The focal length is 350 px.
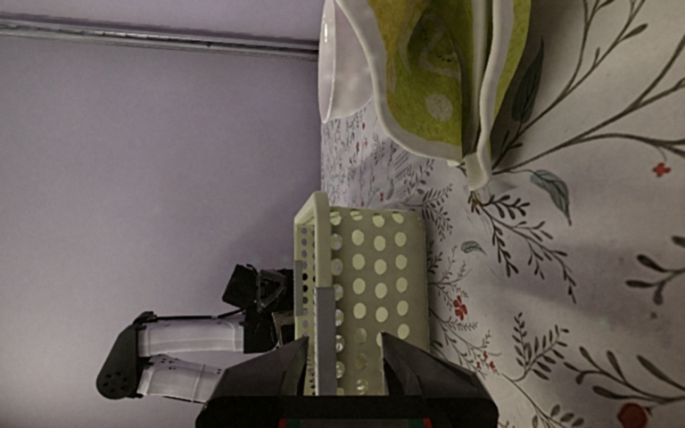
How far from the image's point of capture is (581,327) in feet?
0.410

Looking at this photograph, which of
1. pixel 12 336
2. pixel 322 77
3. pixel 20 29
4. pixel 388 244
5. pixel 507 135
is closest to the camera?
pixel 507 135

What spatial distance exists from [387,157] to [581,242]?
9.12 inches

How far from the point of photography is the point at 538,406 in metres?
0.146

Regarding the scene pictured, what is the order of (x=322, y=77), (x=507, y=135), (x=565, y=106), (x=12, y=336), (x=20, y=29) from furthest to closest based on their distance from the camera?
1. (x=12, y=336)
2. (x=20, y=29)
3. (x=322, y=77)
4. (x=507, y=135)
5. (x=565, y=106)

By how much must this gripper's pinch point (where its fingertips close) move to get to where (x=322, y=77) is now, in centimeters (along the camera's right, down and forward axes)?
(-2.4, -22.8, 21.5)

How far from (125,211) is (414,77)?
34.73 inches

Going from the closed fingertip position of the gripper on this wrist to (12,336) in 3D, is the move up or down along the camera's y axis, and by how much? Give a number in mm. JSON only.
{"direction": "down", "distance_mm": 215}

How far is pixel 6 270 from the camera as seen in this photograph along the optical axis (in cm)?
81.3

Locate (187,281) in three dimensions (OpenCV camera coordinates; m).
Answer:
(-0.389, 0.169, 0.880)

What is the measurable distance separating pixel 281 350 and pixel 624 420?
118 millimetres

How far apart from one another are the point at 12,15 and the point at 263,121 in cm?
59.2

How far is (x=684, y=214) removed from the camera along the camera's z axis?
93 millimetres

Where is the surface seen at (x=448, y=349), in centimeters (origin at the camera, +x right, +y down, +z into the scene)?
(6.7, 8.6, 22.4)

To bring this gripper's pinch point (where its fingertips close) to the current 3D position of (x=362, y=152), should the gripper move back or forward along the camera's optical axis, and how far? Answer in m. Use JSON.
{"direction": "forward", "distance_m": 0.261}

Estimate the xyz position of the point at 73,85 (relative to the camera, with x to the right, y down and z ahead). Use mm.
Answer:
(-627, -300, 817)

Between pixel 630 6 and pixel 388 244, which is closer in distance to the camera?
pixel 630 6

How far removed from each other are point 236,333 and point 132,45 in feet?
2.335

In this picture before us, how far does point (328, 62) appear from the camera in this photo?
1.290ft

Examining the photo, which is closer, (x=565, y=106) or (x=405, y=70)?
(x=565, y=106)

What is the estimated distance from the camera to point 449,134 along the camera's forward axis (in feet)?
0.512

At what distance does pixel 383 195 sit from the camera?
35.6cm

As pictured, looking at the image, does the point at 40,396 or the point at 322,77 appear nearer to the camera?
the point at 322,77

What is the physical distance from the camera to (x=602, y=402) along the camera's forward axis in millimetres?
117

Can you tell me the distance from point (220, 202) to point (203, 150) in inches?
5.38

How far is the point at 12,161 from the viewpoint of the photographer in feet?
2.635

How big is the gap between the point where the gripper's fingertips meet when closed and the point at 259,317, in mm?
505
